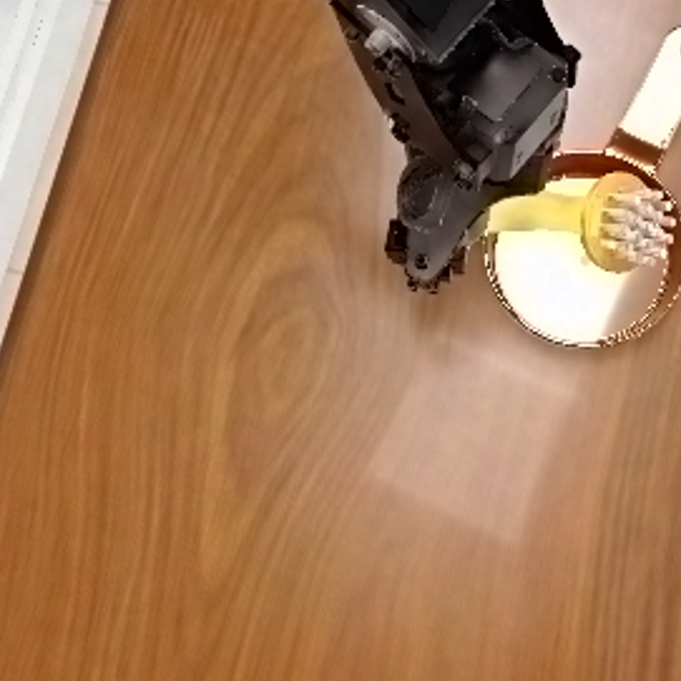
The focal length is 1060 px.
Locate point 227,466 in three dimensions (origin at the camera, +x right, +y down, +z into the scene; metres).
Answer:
(-0.047, 0.052, 0.456)

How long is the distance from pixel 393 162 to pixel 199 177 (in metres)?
0.088

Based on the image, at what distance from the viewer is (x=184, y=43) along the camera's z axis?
48.8 cm

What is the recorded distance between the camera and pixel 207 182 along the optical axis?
47.7 centimetres

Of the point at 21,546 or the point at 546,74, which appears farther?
the point at 21,546

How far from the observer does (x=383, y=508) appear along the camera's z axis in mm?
446

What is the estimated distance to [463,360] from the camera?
0.451m

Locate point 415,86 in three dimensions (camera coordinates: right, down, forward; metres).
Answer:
(0.019, -0.063, 0.260)

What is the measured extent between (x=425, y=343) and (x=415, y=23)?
225 millimetres

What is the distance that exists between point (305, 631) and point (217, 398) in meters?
0.102

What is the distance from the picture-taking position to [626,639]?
42.7cm

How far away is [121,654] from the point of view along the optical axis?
450 mm

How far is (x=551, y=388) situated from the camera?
1.459 ft

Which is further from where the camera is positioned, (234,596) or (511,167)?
(234,596)

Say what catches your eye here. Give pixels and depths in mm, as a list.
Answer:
- yellow brush (601, 214): 424 mm

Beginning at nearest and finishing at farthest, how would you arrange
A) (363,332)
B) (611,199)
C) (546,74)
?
(546,74) < (611,199) < (363,332)

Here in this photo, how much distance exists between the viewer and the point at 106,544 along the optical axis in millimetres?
457
